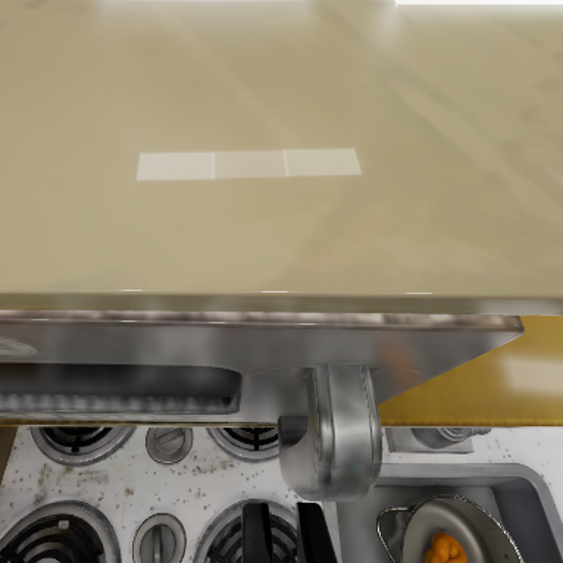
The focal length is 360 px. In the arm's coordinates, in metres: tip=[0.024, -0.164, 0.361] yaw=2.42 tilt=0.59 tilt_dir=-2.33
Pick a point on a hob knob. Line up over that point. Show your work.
Hob knob: pixel (158, 543)
Going straight down, the gripper lands at: (244, 492)
Error right in the image ~ -0.085 m
Error up in the image ~ -0.040 m
Image right, in the arm's axes = (cos(yaw), sin(yaw)) = (cos(2.42), sin(2.42)) = (-0.751, 0.661)
Image up, in the arm's axes = (-sin(yaw), cos(yaw)) = (-0.661, -0.751)
Move = error right * image right + error up * image up = -0.085 * (-0.751, 0.661) + (-0.040) * (-0.661, -0.751) = (0.090, -0.026) m
Goal = tip + move = (0.024, -0.164) + (0.090, -0.026) = (0.114, -0.190) m
Distance to move = sqrt(0.090**2 + (-0.026)**2) = 0.094 m
Lined up before the move (within 0.02 m)? 0.094 >= 0.02, so no
